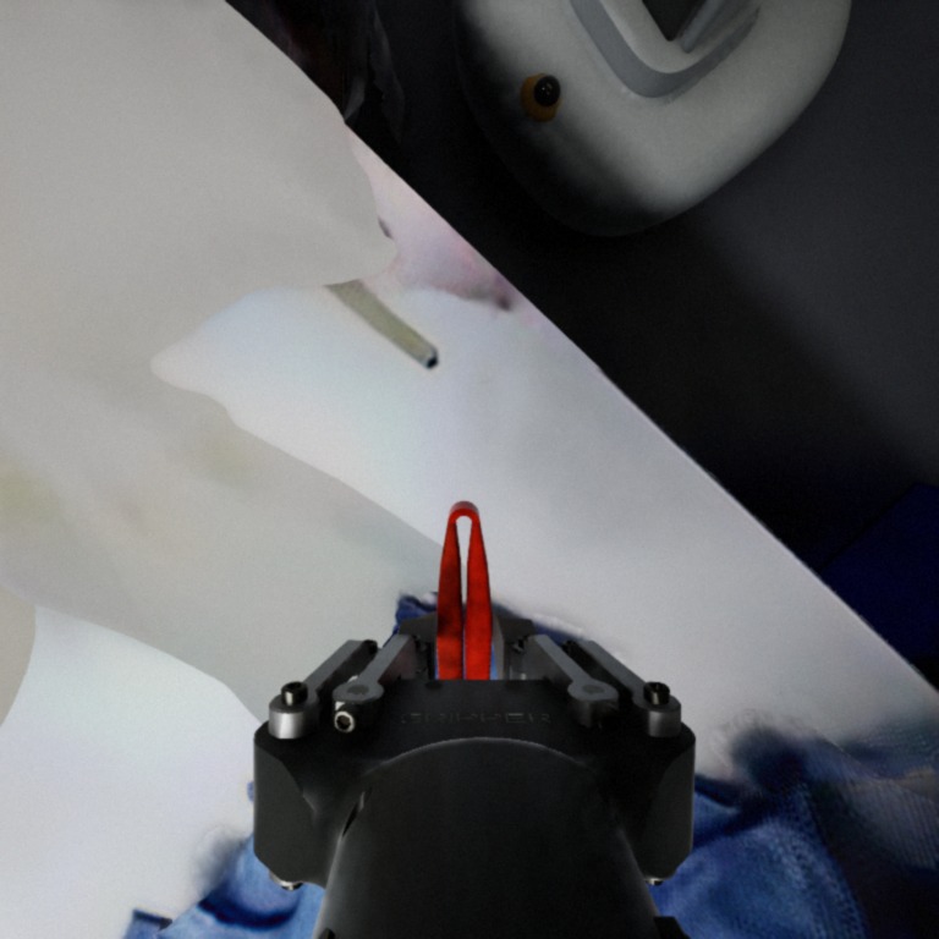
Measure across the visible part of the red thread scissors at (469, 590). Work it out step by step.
True size ~ 2.1 cm
Edge pixels: (438, 590), (490, 590)
Size in the image = 490 - 438 = 52 px
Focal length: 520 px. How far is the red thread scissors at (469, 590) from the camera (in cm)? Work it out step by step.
Distance = focal length * true size / size in the image = 520 * 2.1 / 52 = 21.0 cm
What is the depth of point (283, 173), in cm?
24.5
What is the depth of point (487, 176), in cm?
105.5
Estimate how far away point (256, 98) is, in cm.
24.0
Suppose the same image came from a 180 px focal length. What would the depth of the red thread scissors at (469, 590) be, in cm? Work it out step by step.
Distance = focal length * true size / size in the image = 180 * 2.1 / 52 = 7.3 cm
